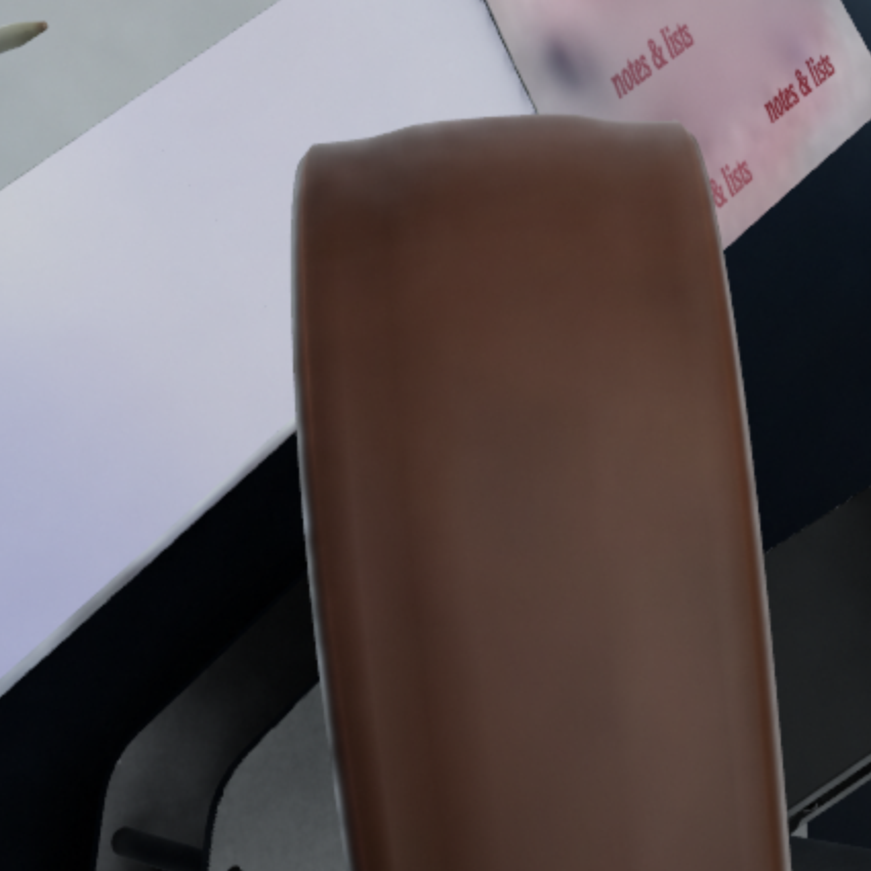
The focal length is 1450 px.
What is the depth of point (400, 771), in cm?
7.7
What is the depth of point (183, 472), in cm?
44.9
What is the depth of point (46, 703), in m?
1.167
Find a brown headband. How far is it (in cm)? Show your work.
Pixel: (537, 415)
Edge pixels: (307, 558), (757, 517)
Size in the image = sqrt((757 - 307)**2 + (558 - 517)**2) = 452 px
Real size ~ 2.7 cm
Distance = focal length * real size / size in the image = 1450 * 2.7 / 452 = 8.7 cm
